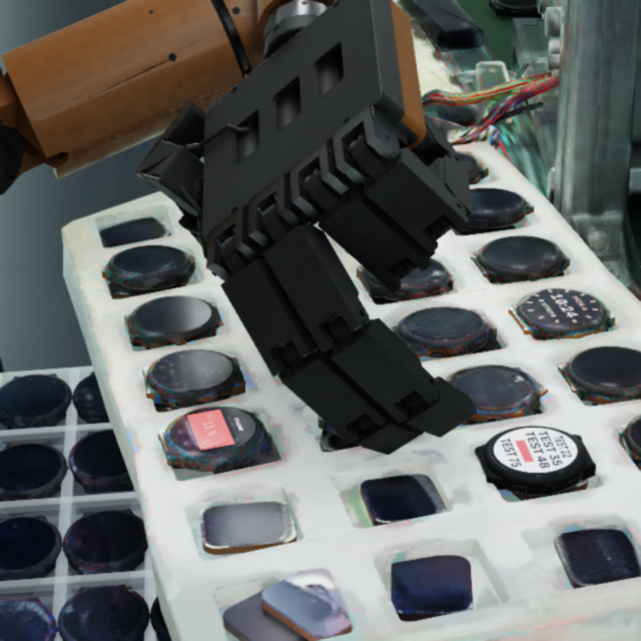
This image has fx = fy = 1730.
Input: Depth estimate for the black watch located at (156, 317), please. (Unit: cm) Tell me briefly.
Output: Close to 104.9 cm.
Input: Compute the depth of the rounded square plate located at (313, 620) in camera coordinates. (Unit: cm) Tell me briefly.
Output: 79.3 cm, roughly.
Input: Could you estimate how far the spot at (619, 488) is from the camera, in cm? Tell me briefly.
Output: That's 87.3 cm.
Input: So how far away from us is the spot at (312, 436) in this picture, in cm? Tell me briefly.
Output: It's roughly 93.0 cm from the lens.
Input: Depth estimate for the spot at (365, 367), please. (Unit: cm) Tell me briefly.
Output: I'd estimate 84.5 cm.
